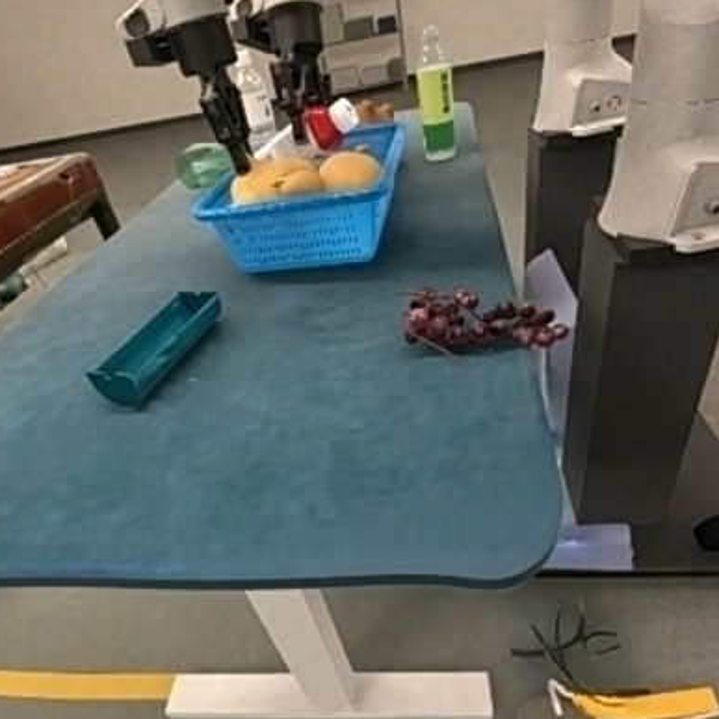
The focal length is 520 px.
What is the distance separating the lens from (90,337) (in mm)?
694

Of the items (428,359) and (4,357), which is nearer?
(428,359)

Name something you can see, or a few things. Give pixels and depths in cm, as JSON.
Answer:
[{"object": "blue basket", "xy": [285, 251], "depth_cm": 72.5}, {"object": "teal trough", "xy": [132, 381], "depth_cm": 51.8}, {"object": "green tea bottle", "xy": [433, 99], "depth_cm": 99.5}]

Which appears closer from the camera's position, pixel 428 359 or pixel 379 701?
pixel 428 359

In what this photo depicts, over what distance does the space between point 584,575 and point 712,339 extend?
0.56 meters

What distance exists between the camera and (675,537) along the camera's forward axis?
101.5cm

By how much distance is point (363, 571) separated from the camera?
344 mm

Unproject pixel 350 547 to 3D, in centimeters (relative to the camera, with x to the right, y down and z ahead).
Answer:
(-0.6, 13.4, 35.9)

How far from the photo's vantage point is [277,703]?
0.92m

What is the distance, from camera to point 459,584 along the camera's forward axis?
33.8 centimetres

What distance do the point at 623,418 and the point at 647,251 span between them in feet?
0.88

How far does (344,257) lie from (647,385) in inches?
17.76

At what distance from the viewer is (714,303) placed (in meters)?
0.64

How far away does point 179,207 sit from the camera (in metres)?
1.11

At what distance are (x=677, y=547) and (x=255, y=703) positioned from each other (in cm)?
86.2

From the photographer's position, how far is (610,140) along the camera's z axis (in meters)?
1.01

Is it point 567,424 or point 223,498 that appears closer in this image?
point 223,498

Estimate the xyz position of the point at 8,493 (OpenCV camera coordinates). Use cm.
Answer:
(-31.6, 12.3, 46.8)
